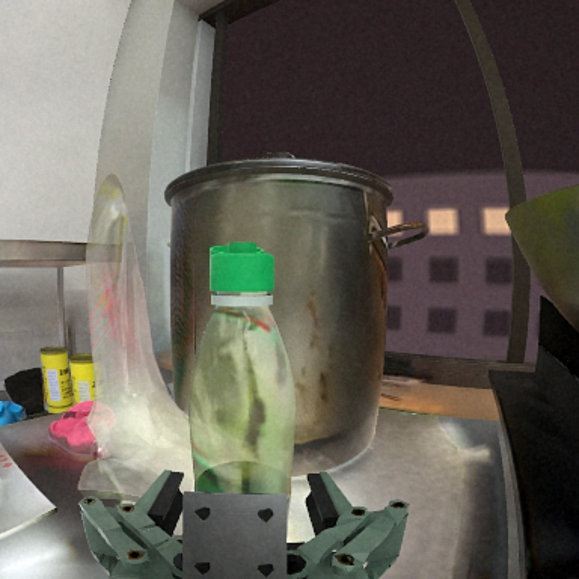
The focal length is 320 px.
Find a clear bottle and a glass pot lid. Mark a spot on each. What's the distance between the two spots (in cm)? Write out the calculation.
Clear bottle: pixel (235, 451), depth ≈ 14.4 cm
Glass pot lid: pixel (288, 159), depth ≈ 27.9 cm
Offset in the image plane ≈ 20.4 cm
Depth offset = 27.9 - 14.4 = 13.5 cm
Straight-line distance = √(offset in the image plane² + depth offset²) = √(20.4² + 13.5²) = 24.5 cm
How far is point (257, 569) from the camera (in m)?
0.06
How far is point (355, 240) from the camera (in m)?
0.31
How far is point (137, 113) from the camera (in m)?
1.06
